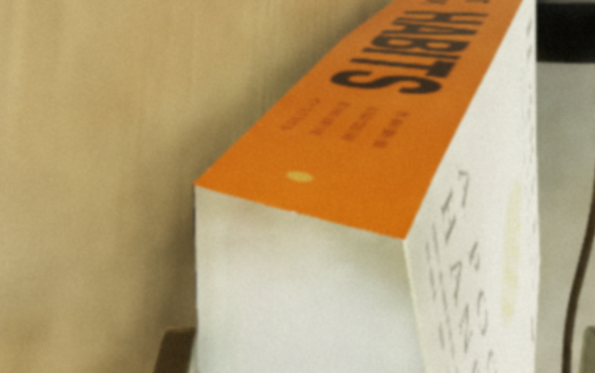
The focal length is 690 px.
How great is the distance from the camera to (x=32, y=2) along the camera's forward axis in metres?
0.119

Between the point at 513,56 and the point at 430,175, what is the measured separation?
112mm

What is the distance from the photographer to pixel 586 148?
604mm

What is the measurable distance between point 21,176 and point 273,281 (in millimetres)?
51

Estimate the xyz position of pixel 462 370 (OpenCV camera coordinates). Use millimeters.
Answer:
(36, 40, 153)

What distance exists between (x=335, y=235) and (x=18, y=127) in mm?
59

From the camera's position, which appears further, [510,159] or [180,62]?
[510,159]

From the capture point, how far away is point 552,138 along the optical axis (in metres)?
0.615

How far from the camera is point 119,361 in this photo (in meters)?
0.152

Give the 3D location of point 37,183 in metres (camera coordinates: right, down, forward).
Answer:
(-0.048, -0.001, 0.124)

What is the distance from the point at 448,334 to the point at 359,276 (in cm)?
3.0

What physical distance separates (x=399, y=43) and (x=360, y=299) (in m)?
0.107

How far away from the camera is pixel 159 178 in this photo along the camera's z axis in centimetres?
15.8

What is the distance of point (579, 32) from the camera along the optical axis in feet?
1.578

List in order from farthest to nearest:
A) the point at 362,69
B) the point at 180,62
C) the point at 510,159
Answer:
the point at 510,159 → the point at 362,69 → the point at 180,62

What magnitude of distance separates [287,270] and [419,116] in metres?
0.054

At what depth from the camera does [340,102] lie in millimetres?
169

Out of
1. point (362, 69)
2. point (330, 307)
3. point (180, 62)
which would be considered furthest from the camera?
point (362, 69)

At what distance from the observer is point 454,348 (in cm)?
14.8

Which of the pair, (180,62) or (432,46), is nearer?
(180,62)

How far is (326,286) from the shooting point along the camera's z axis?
0.129 m

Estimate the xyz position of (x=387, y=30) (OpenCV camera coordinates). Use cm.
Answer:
(2.9, -5.0, 22.4)
